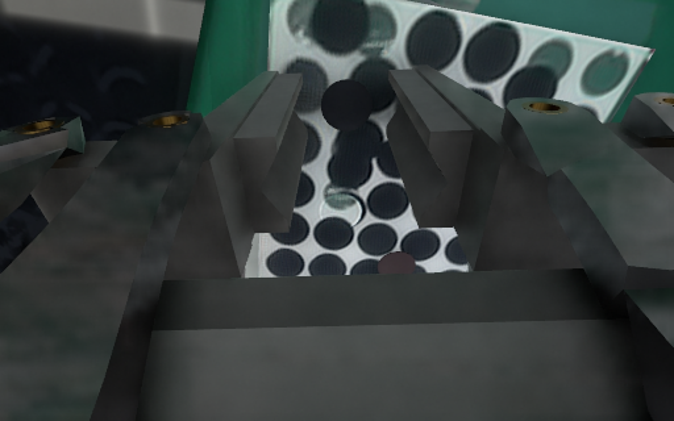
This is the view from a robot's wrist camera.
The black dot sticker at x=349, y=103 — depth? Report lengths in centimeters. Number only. 11.3
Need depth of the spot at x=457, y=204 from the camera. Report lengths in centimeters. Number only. 6.6
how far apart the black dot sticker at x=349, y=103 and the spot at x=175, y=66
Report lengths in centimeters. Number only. 5.9
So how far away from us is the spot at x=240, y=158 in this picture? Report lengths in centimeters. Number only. 6.1
